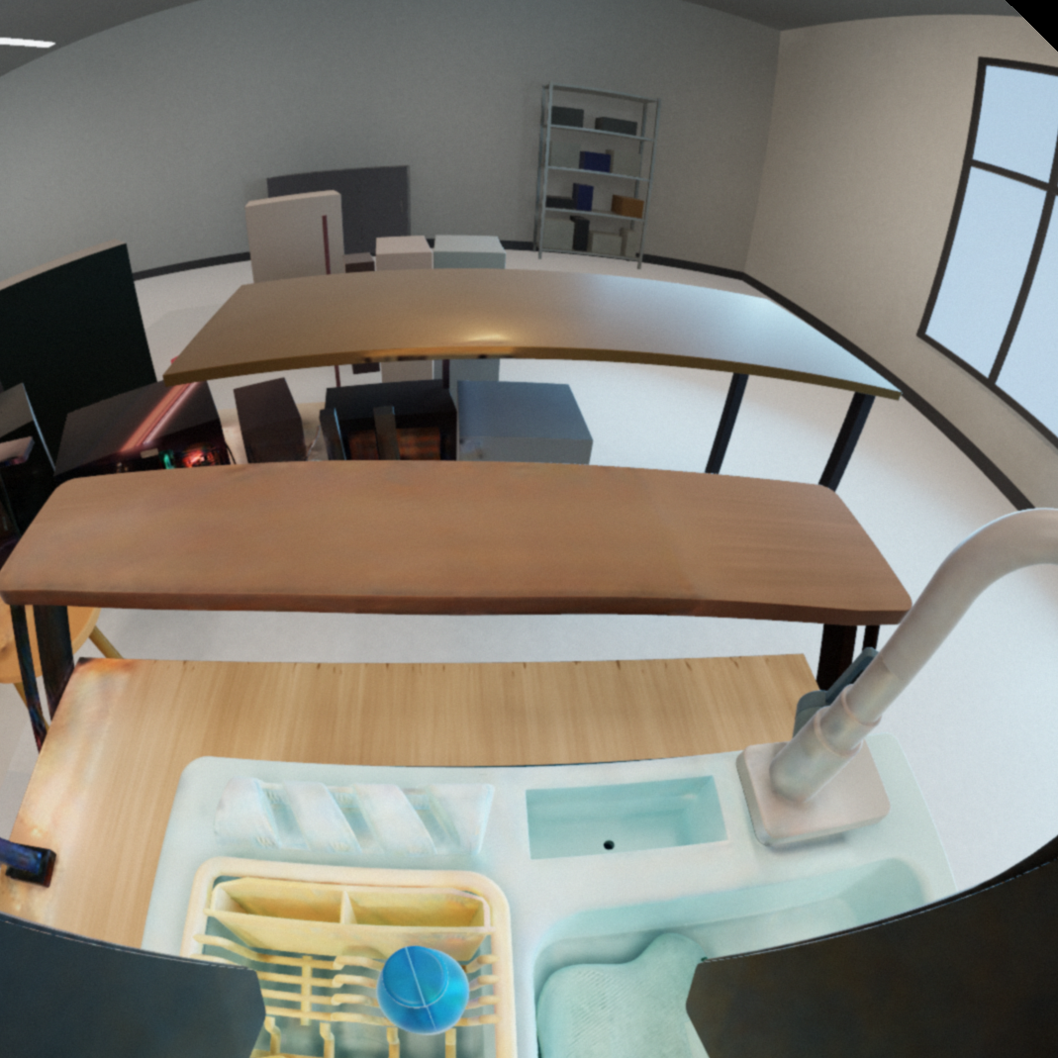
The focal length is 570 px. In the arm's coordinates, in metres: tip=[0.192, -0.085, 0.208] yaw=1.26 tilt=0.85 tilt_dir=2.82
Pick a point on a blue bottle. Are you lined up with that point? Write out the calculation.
Blue bottle: at (414, 975)
Spot straight below the gripper: (458, 1024)
Offset right in the picture: about -0.013 m
Offset up in the picture: about 0.012 m
Picture right, in the arm's axes = (cos(yaw), sin(yaw)) = (cos(1.26), sin(1.26)) = (0.306, 0.952)
Picture up, in the arm's axes = (-sin(yaw), cos(yaw)) = (-0.952, 0.306)
Move = offset right * picture right + offset up * picture up = -0.013 * (0.306, 0.952) + 0.012 * (-0.952, 0.306) = (-0.015, -0.009) m
Target = tip + move = (0.192, -0.085) + (-0.015, -0.009) = (0.177, -0.094) m
Distance to move = sqrt((-0.015)^2 + (-0.009)^2) = 0.017 m
Lined up (within 0.02 m)? 0.017 < 0.02, so yes
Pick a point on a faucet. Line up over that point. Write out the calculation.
Faucet: at (768, 815)
Spot straight below the gripper: (458, 1024)
Offset right in the picture: about 0.140 m
Offset up in the picture: about 0.077 m
Picture right, in the arm's axes = (cos(yaw), sin(yaw)) = (cos(1.26), sin(1.26)) = (0.306, 0.952)
Picture up, in the arm's axes = (-sin(yaw), cos(yaw)) = (-0.952, 0.306)
Move = offset right * picture right + offset up * picture up = 0.140 * (0.306, 0.952) + 0.077 * (-0.952, 0.306) = (-0.030, 0.157) m
Target = tip + move = (0.192, -0.085) + (-0.030, 0.157) = (0.162, 0.072) m
Distance to move = sqrt((-0.030)^2 + 0.157^2) = 0.160 m
Lined up before moving (within 0.02 m)? 0.160 >= 0.02, so no
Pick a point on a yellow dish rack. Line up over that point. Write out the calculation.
Yellow dish rack: at (388, 919)
Spot straight below the gripper: (458, 1024)
Offset right in the picture: about -0.030 m
Offset up in the picture: about 0.047 m
Picture right, in the arm's axes = (cos(yaw), sin(yaw)) = (cos(1.26), sin(1.26)) = (0.306, 0.952)
Picture up, in the arm's axes = (-sin(yaw), cos(yaw)) = (-0.952, 0.306)
Move = offset right * picture right + offset up * picture up = -0.030 * (0.306, 0.952) + 0.047 * (-0.952, 0.306) = (-0.054, -0.014) m
Target = tip + move = (0.192, -0.085) + (-0.054, -0.014) = (0.138, -0.099) m
Distance to move = sqrt((-0.054)^2 + (-0.014)^2) = 0.056 m
Lined up before moving (within 0.02 m)? 0.056 >= 0.02, so no
